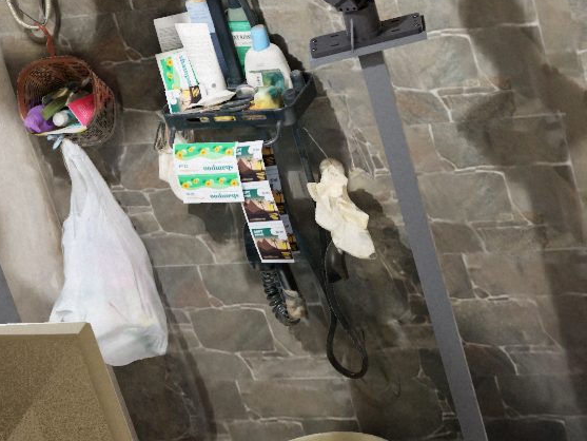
[request] Tell me how wide the conditioner sachet strip at pixel (258, 166) is. Answer in feet.
[reply] 0.3 ft
[request] The white plastic bag at pixel (91, 240) is how far from the camera? Answer in feet.
[reply] The camera is 14.1 ft from the white plastic bag at pixel (91, 240).
[request] Let me know the depth of the green shampoo sachet strip at pixel (198, 184). Answer in feet.
[reply] I'd estimate 13.5 ft.
[request] please estimate depth for the conditioner sachet strip at pixel (258, 166)
Answer in feet.
[reply] It's roughly 13.3 ft from the lens.
[request] What's the camera's distance to the beige bath cloth at pixel (330, 193)? Answer in feet.
[reply] Around 13.5 ft.
